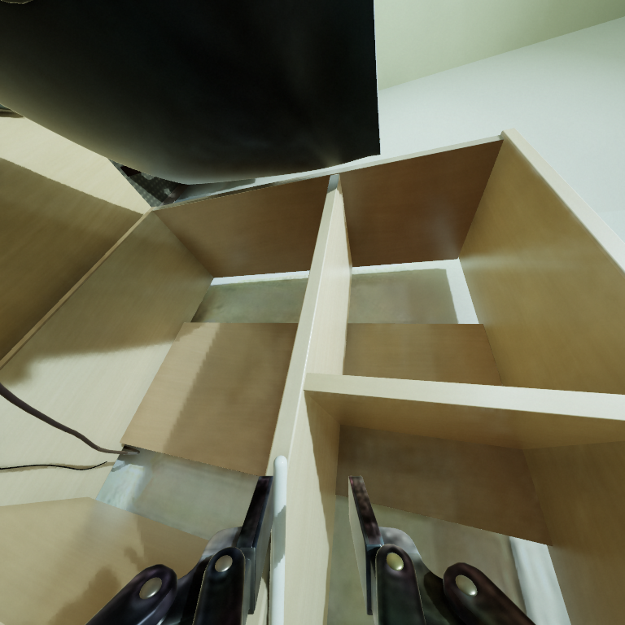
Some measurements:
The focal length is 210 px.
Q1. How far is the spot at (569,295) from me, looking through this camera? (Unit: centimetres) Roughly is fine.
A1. It's roughly 22 centimetres from the lens.

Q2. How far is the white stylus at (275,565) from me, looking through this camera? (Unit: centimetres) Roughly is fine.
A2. It's roughly 13 centimetres from the lens.

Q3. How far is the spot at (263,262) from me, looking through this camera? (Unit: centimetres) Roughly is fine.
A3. It's roughly 64 centimetres from the lens.

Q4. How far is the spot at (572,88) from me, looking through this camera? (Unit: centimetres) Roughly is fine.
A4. It's roughly 91 centimetres from the lens.

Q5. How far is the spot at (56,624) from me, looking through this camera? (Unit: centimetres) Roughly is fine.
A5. It's roughly 16 centimetres from the lens.

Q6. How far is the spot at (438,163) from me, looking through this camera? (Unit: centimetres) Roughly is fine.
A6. It's roughly 37 centimetres from the lens.

